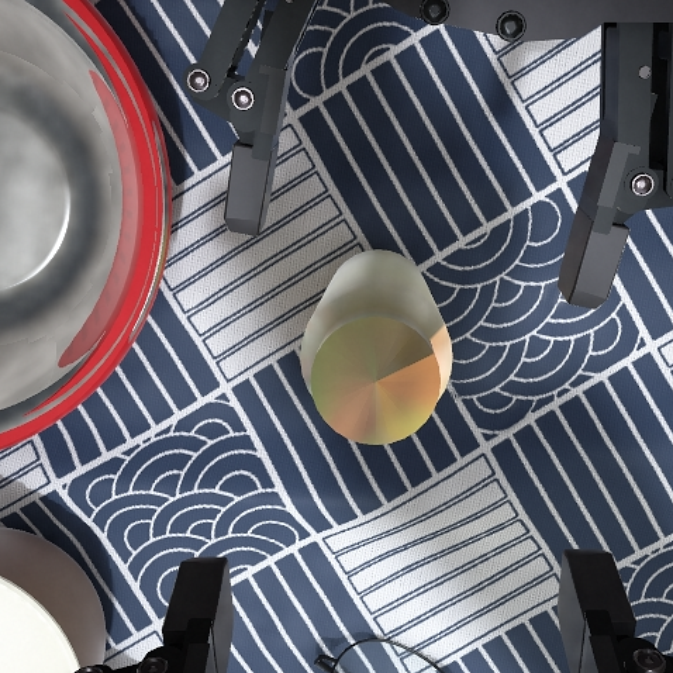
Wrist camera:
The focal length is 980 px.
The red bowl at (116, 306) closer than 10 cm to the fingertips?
nope

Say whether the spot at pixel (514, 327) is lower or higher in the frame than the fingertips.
higher

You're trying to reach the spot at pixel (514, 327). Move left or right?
right

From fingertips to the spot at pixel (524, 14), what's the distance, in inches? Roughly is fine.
4

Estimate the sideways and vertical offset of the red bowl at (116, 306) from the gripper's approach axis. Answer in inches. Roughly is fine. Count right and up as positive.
-4, -1

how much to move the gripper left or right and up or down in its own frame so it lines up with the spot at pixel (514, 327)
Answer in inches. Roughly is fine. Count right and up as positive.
2, -2

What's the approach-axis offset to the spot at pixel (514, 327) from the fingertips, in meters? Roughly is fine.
0.21

